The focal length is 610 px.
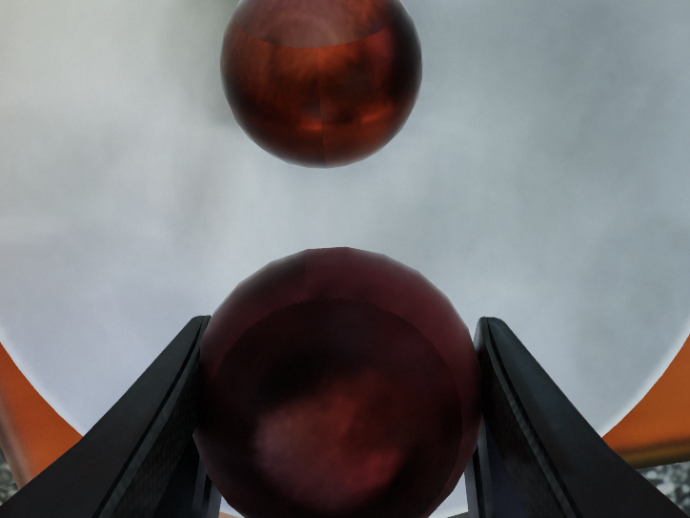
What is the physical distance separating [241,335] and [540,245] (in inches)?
4.44

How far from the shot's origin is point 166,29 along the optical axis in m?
0.156

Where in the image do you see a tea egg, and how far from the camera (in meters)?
(295, 364), 0.080 meters

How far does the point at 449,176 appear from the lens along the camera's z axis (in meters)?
0.178

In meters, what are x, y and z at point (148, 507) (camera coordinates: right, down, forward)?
(-0.023, 0.029, 0.072)

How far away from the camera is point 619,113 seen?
5.91 inches

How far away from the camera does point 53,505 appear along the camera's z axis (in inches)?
2.48

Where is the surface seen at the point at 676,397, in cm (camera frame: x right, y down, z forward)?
(11.2, 4.7, 20.7)

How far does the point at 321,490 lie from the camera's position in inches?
3.15

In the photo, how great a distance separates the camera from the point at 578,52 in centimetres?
15.0

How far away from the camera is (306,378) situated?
79 mm

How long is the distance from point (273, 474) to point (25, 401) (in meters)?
0.166

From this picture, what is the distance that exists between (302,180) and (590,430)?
0.122 m

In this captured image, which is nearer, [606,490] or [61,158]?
[606,490]

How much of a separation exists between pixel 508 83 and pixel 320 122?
64 millimetres

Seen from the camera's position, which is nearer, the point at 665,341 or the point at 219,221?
the point at 665,341

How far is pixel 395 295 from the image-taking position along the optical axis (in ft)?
0.286
